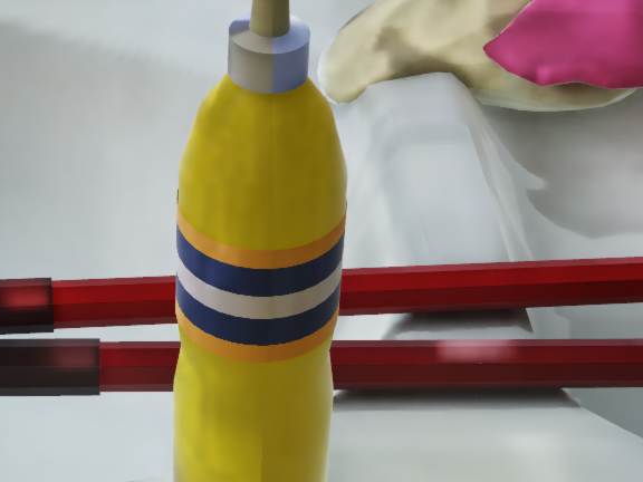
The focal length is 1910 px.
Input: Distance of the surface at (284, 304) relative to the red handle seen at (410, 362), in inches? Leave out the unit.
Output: 6.3
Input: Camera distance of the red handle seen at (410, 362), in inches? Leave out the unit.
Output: 32.9
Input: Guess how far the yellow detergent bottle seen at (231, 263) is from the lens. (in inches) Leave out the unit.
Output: 26.6
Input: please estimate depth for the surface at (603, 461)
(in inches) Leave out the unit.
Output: 32.4
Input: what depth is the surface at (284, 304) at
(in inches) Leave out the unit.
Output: 27.0
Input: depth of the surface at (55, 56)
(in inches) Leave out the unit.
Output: 45.0
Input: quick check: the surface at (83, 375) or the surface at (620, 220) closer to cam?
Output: surface at (83, 375)
